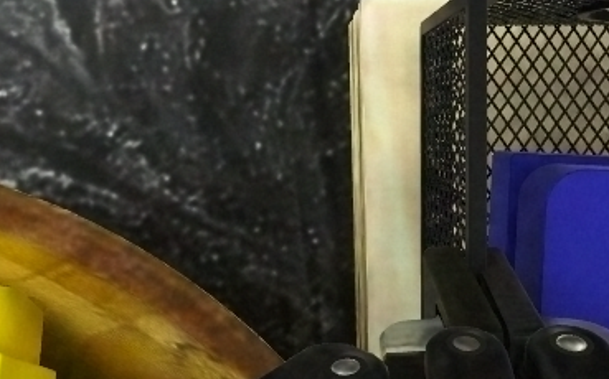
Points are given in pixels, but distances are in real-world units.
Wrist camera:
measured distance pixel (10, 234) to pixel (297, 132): 12 cm
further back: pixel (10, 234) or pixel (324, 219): pixel (324, 219)
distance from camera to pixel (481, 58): 16 cm
